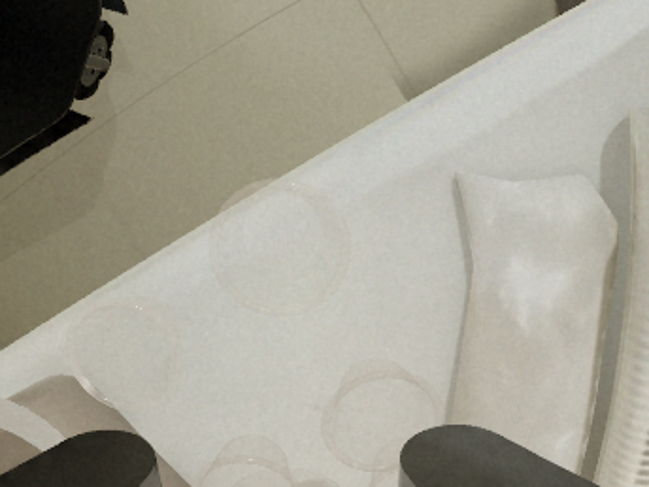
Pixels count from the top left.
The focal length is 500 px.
**the depth at the spot at pixel <425, 438> (metres)?**
I'd estimate 0.085 m.

**how much further is the crumpled white sleeve at <538, 333> than the spot at pixel <19, 397> from the cam
Use metres.**
About 0.025 m further away.

**Tell me the distance from the camera to the spot at pixel <168, 465>. Use metres.**
0.207 m from the camera.

**From where the camera stands, is the spot at pixel <49, 114> or the spot at pixel <472, 253> closer?**
the spot at pixel <472, 253>

**Could you work out the distance between the spot at pixel <168, 465> and the crumpled white sleeve at <538, 333> (metres)?**
It's about 0.169 m.

**distance from camera to the spot at pixel <500, 289> (metres)?**
Estimated at 0.184 m.

**Estimate, in the real 3D scene, the distance from the spot at pixel <19, 397> to the spot at pixel <49, 114>. Use metres.**
That's roughly 0.592 m.

**how far between the spot at pixel <500, 289> and the spot at pixel <644, 191>
Use metres.**
They're about 0.068 m apart.

